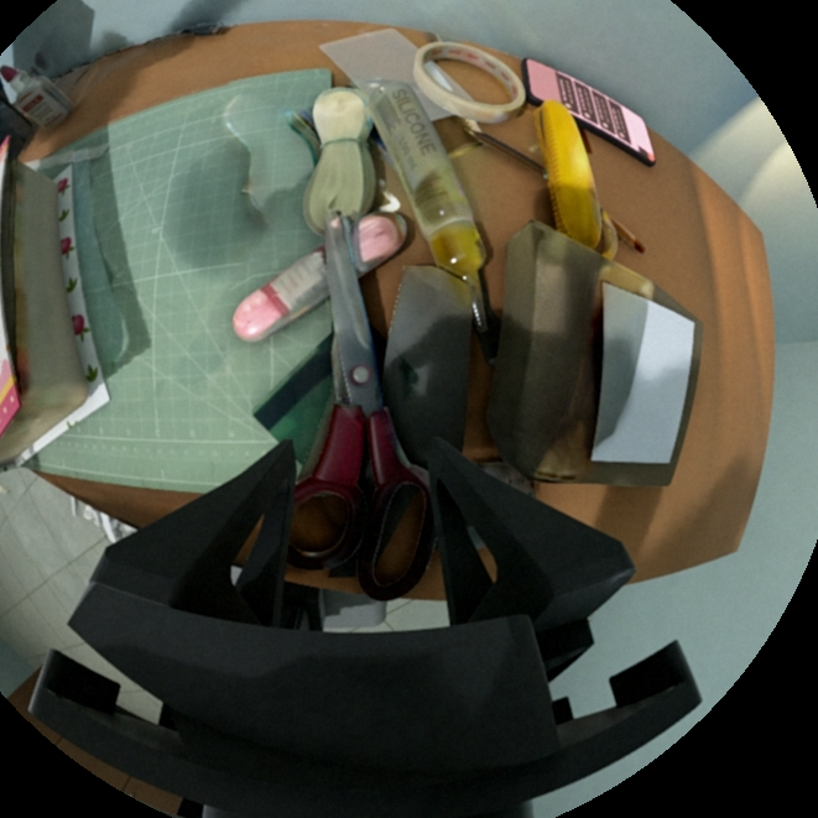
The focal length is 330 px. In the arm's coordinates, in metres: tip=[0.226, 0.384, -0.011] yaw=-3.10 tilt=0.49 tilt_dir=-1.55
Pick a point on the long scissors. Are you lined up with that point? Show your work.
Long scissors: pixel (339, 454)
Spot straight below the gripper: (360, 429)
Error right in the picture ≈ -0.011 m
Error up in the picture ≈ -0.013 m
Picture right, in the arm's axes = (cos(yaw), sin(yaw)) = (cos(-3.10), sin(-3.10)) = (-0.999, -0.042)
Picture up, in the arm's axes = (-sin(yaw), cos(yaw)) = (0.042, -0.999)
Move = error right × picture right + error up × picture up = -0.011 × (-0.999, -0.042) + (-0.013) × (0.042, -0.999) = (0.010, 0.013) m
Goal = tip + move = (0.226, 0.384) + (0.010, 0.013) = (0.236, 0.397) m
Distance to move = √(0.010² + 0.013²) = 0.016 m
Lined up (within 0.02 m)? 0.016 < 0.02, so yes
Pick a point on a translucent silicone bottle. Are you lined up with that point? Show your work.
Translucent silicone bottle: pixel (389, 113)
Spot straight below the gripper: (360, 429)
Error right in the picture ≈ 0.019 m
Error up in the picture ≈ 0.180 m
Picture right, in the arm's axes = (cos(yaw), sin(yaw)) = (cos(-3.10), sin(-3.10)) = (-0.999, -0.042)
Picture up, in the arm's axes = (-sin(yaw), cos(yaw)) = (0.042, -0.999)
Move = error right × picture right + error up × picture up = 0.019 × (-0.999, -0.042) + 0.180 × (0.042, -0.999) = (-0.011, -0.181) m
Goal = tip + move = (0.226, 0.384) + (-0.011, -0.181) = (0.215, 0.203) m
Distance to move = √((-0.011)² + (-0.181)²) = 0.181 m
Lined up (within 0.02 m)? 0.181 ≥ 0.02, so no
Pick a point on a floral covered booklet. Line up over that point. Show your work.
Floral covered booklet: pixel (11, 253)
Spot straight below the gripper: (360, 429)
Error right in the picture ≈ -0.227 m
Error up in the picture ≈ 0.109 m
Picture right, in the arm's axes = (cos(yaw), sin(yaw)) = (cos(-3.10), sin(-3.10)) = (-0.999, -0.042)
Picture up, in the arm's axes = (-sin(yaw), cos(yaw)) = (0.042, -0.999)
Move = error right × picture right + error up × picture up = -0.227 × (-0.999, -0.042) + 0.109 × (0.042, -0.999) = (0.231, -0.099) m
Goal = tip + move = (0.226, 0.384) + (0.231, -0.099) = (0.457, 0.285) m
Distance to move = √(0.231² + (-0.099)²) = 0.251 m
Lined up before moving (within 0.02 m)? 0.251 ≥ 0.02, so no
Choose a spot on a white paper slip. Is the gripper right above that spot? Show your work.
White paper slip: pixel (649, 374)
Spot straight below the gripper: (360, 429)
Error right in the picture ≈ 0.161 m
Error up in the picture ≈ 0.026 m
Picture right, in the arm's axes = (cos(yaw), sin(yaw)) = (cos(-3.10), sin(-3.10)) = (-0.999, -0.042)
Picture up, in the arm's axes = (-sin(yaw), cos(yaw)) = (0.042, -0.999)
Move = error right × picture right + error up × picture up = 0.161 × (-0.999, -0.042) + 0.026 × (0.042, -0.999) = (-0.160, -0.033) m
Goal = tip + move = (0.226, 0.384) + (-0.160, -0.033) = (0.066, 0.351) m
Distance to move = √((-0.160)² + (-0.033)²) = 0.163 m
Lined up (within 0.02 m)? 0.163 ≥ 0.02, so no
